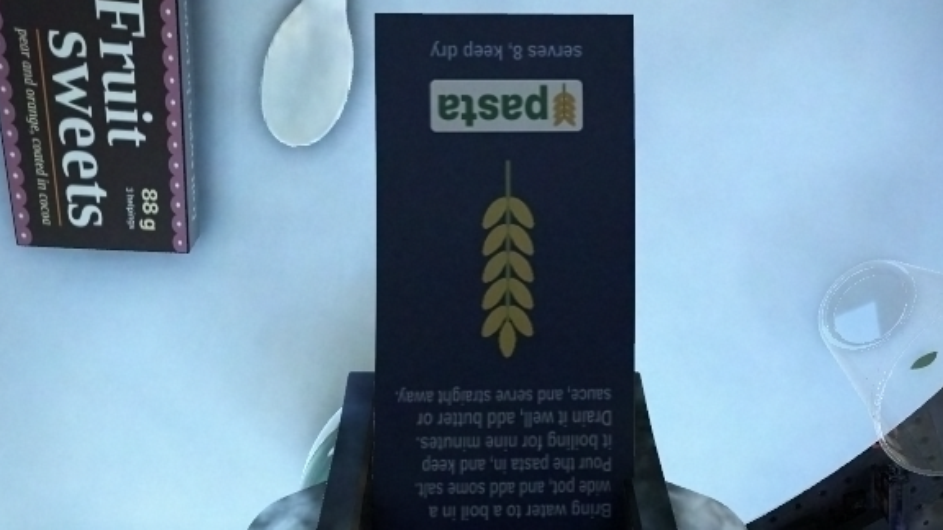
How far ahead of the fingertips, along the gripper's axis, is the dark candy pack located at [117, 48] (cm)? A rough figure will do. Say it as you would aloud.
fourteen centimetres
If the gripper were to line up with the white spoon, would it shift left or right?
left
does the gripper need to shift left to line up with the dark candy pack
yes
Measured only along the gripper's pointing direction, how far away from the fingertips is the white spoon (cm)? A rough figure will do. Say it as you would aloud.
seventeen centimetres
